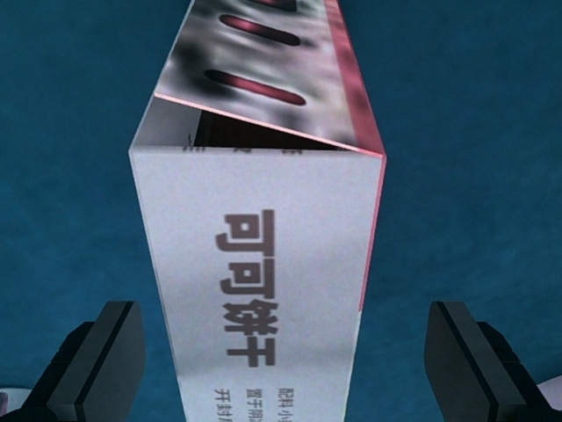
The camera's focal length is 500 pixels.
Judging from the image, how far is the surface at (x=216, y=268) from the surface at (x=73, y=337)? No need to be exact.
Around 4 centimetres.
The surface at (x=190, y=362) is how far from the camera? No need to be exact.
12 centimetres.
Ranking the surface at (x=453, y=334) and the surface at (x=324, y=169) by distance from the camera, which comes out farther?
That would be the surface at (x=453, y=334).
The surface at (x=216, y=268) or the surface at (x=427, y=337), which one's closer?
The surface at (x=216, y=268) sits closer.
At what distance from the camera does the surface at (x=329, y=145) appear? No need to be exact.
Its depth is about 13 centimetres.
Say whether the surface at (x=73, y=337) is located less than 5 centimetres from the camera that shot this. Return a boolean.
False
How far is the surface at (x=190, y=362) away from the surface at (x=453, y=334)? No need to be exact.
That's roughly 6 centimetres.
